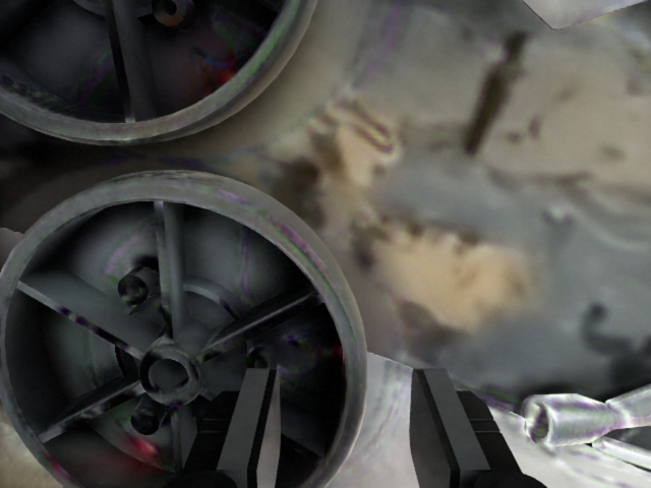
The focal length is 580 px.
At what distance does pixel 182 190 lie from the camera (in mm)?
145

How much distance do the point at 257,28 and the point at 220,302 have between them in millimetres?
78

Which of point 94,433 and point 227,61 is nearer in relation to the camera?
point 227,61

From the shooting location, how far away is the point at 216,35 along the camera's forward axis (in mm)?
160

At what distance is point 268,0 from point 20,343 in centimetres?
12.2

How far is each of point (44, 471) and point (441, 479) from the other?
154mm

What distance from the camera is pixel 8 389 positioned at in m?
0.167

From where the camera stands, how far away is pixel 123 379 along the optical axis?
0.179 meters

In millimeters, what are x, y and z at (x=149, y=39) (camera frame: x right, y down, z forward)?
(-49, -57, 161)

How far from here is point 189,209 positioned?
16.9 cm

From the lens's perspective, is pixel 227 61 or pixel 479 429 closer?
pixel 479 429

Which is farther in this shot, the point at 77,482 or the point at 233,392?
the point at 77,482

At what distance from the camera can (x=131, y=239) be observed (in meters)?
0.173

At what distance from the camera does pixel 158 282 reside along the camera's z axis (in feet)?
0.564

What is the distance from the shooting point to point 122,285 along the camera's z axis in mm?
165

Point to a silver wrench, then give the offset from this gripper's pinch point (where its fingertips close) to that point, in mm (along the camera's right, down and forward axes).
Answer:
(553, 422), offset (70, 20, 64)

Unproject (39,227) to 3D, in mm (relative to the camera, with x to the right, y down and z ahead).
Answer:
(-75, -4, 153)

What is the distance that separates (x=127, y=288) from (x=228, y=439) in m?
0.079
